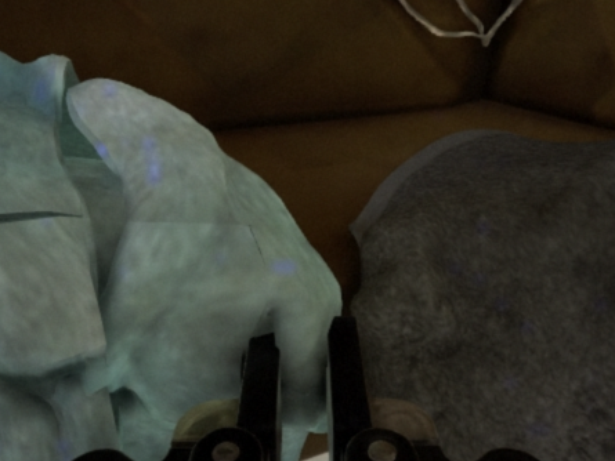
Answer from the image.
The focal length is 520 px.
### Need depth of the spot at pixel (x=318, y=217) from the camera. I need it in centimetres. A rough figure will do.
26 cm

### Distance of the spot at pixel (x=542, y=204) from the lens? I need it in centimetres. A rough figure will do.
19 cm

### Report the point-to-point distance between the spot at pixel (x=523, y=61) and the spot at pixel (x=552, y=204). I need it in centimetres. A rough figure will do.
39 cm

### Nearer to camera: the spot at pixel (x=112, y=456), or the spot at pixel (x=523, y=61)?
the spot at pixel (x=112, y=456)

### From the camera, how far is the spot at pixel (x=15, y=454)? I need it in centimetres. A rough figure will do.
11 cm

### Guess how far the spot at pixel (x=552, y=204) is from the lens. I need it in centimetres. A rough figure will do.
18 cm

